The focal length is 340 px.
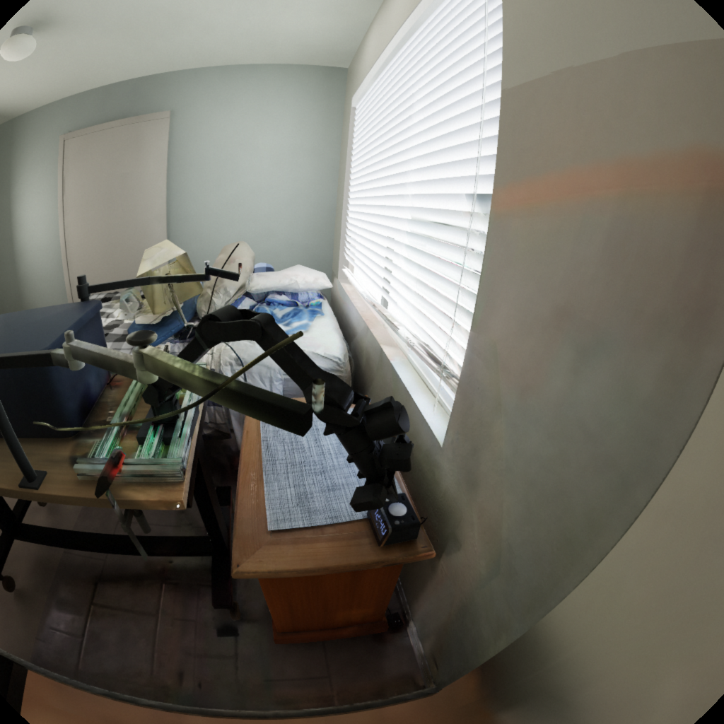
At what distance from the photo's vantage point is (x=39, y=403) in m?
0.56

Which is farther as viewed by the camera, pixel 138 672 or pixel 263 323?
pixel 138 672

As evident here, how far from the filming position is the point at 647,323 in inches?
10.56

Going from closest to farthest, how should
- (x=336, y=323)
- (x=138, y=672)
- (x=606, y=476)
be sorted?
(x=606, y=476)
(x=138, y=672)
(x=336, y=323)

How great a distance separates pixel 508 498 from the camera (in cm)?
51.8

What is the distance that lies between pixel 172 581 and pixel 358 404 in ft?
3.78

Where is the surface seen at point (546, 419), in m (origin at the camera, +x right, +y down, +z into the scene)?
(0.268, 0.084, 0.437)

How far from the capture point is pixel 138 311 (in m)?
1.59

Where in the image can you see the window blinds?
(388, 53)

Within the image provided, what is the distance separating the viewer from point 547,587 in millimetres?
383

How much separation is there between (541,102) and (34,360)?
0.93 metres

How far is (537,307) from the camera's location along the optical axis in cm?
45.3

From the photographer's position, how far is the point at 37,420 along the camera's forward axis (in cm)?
57.6

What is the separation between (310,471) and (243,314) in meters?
0.44

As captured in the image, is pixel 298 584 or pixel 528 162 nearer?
pixel 528 162

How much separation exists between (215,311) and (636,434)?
651 millimetres

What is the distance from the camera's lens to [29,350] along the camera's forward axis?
510mm

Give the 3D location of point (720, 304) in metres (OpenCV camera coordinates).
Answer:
(0.322, -0.052, 0.177)
